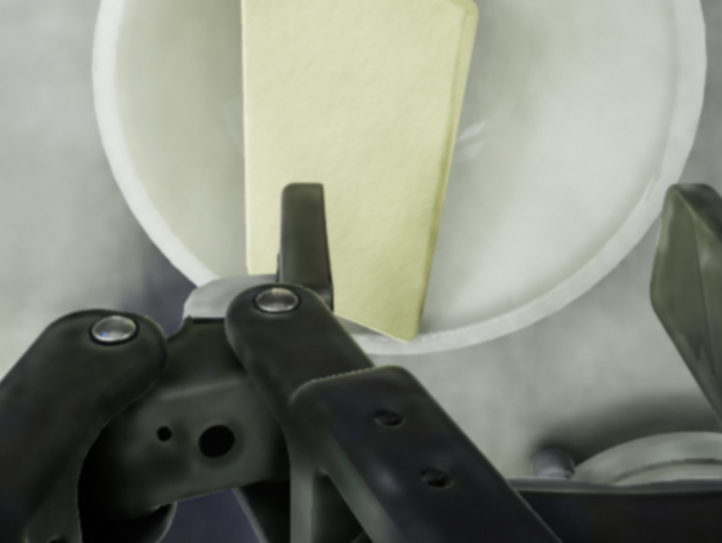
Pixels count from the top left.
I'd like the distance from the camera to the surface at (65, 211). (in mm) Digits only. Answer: 276
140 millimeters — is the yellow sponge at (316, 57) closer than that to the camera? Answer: no
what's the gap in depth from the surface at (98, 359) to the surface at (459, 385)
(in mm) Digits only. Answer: 188
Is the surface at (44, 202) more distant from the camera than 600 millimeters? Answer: no
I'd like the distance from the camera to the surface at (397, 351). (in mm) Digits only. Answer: 230
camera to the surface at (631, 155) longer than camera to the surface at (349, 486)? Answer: yes
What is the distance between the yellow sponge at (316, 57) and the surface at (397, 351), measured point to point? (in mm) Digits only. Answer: 67
